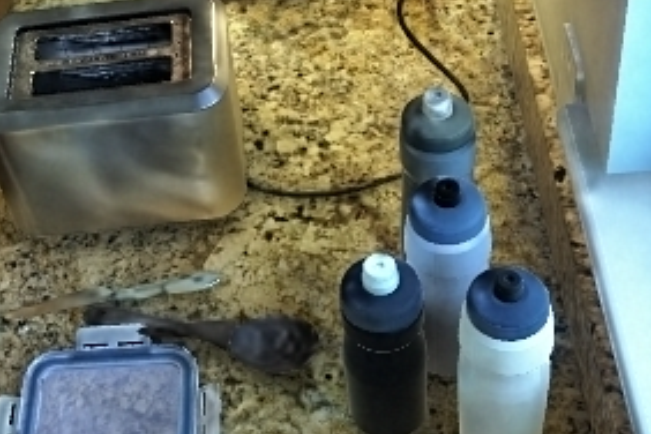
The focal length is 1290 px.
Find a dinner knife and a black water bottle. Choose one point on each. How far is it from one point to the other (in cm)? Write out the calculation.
Dinner knife: pixel (93, 296), depth ~ 136.4 cm
Black water bottle: pixel (391, 322), depth ~ 105.8 cm
Difference across the image ~ 26.6 cm
Depth difference = 136.4 - 105.8 = 30.6 cm
Total distance = sqrt(difference across the image**2 + depth difference**2) = sqrt(26.6**2 + 30.6**2) = 40.5 cm
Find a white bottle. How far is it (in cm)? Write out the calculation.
Position in the image: (492, 388)
Edge pixels: (457, 365), (549, 370)
Apparent size = sqrt((549 - 457)**2 + (370 - 365)**2) = 92 px
True size ~ 7.4 cm
Distance from the camera = focal length * true size / apparent size = 1290 * 7.4 / 92 = 103.8 cm
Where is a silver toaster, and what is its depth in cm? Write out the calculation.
Position in the image: (114, 109)
Edge pixels: (95, 2), (120, 230)
Apparent size = sqrt((120 - 95)**2 + (230 - 2)**2) = 229 px
True size ~ 24.7 cm
Distance from the camera = focal length * true size / apparent size = 1290 * 24.7 / 229 = 139.1 cm
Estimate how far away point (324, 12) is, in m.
1.640
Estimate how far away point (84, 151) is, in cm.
131.8
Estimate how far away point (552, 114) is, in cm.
132.7
